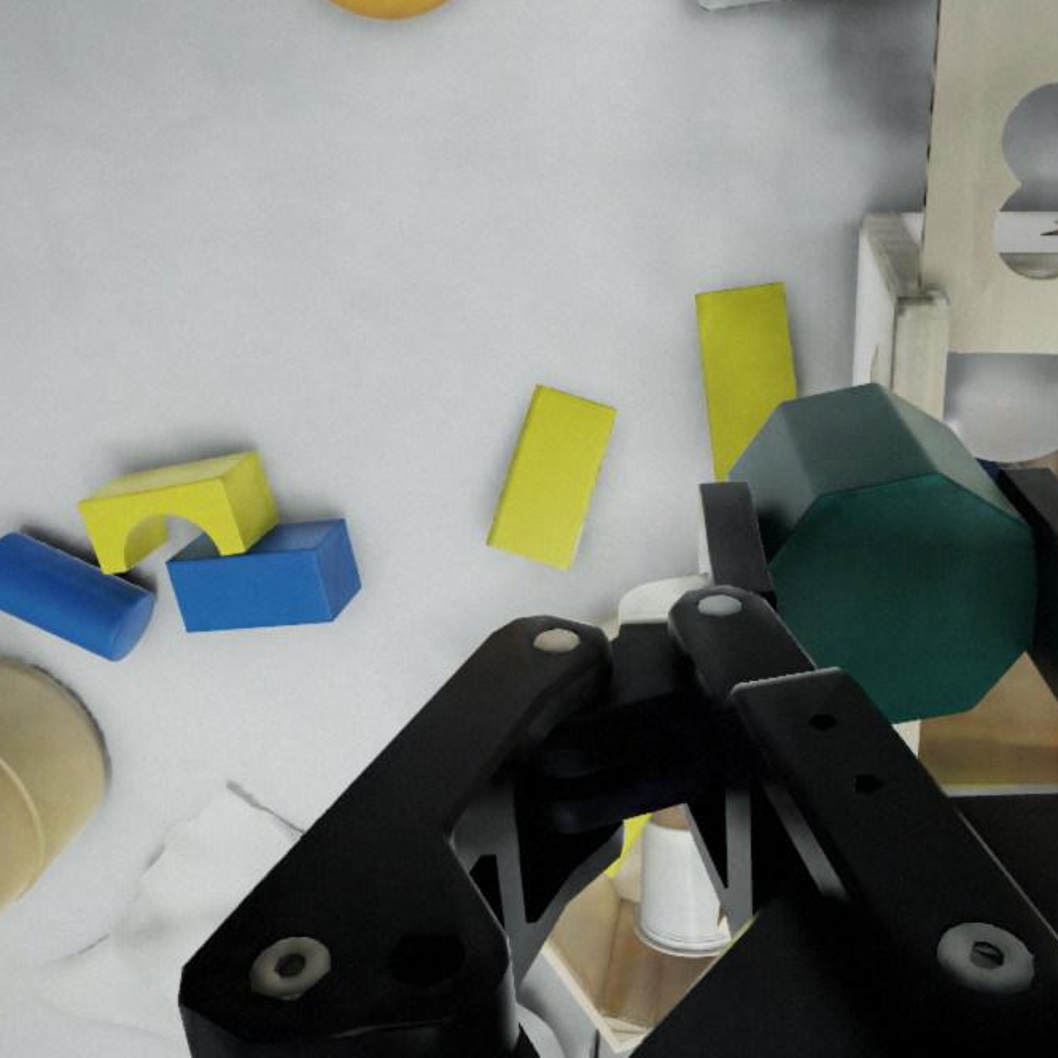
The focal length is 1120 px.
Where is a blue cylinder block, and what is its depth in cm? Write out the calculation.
Position in the image: (99, 602)
Endpoints: (47, 631), (80, 560)
Size in pixels = sqrt((80 - 47)**2 + (631 - 560)**2) = 78 px
Real size ~ 2.9 cm
Distance from the camera = focal length * real size / size in pixels = 1120 * 2.9 / 78 = 41.6 cm
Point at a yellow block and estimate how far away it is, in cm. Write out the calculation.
Position in the image: (570, 438)
Endpoints: (528, 558), (578, 396)
Size in pixels = sqrt((578 - 528)**2 + (558 - 396)**2) = 170 px
Real size ~ 6.0 cm
Distance from the camera = focal length * real size / size in pixels = 1120 * 6.0 / 170 = 39.5 cm
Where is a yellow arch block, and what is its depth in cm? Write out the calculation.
Position in the image: (198, 497)
Endpoints: (87, 531), (271, 497)
Size in pixels = sqrt((271 - 87)**2 + (531 - 497)**2) = 187 px
Real size ~ 6.7 cm
Distance from the camera = focal length * real size / size in pixels = 1120 * 6.7 / 187 = 40.1 cm
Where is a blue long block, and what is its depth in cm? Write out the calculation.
Position in the image: (317, 571)
Endpoints: (171, 586), (357, 568)
Size in pixels = sqrt((357 - 171)**2 + (586 - 568)**2) = 187 px
Real size ~ 6.8 cm
Distance from the camera = focal length * real size / size in pixels = 1120 * 6.8 / 187 = 40.7 cm
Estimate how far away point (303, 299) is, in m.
0.404
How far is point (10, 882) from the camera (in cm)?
42.9
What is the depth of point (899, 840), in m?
0.082
